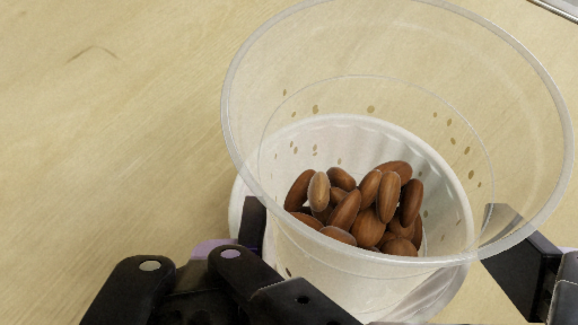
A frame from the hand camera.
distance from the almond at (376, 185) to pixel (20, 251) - 22.5 cm
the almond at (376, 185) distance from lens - 19.4 cm
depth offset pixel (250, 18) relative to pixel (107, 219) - 10.4 cm
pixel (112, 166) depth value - 32.6 cm
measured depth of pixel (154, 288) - 10.2 cm
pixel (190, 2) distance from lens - 41.6 cm
